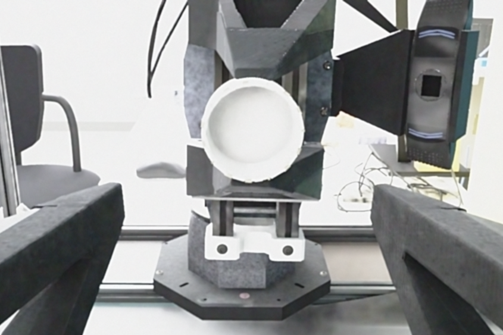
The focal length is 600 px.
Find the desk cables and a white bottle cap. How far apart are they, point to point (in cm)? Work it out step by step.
Desk cables: at (343, 210), depth ≈ 97.3 cm
White bottle cap: at (233, 141), depth ≈ 19.4 cm
Difference in the image plane ≈ 18.5 cm
Depth difference = 97.3 - 19.4 = 77.9 cm
Distance = √(difference in the image plane² + depth difference²) = √(18.5² + 77.9²) = 80.1 cm
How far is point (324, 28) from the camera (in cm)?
22.9
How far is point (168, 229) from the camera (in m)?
0.854
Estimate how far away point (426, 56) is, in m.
0.309
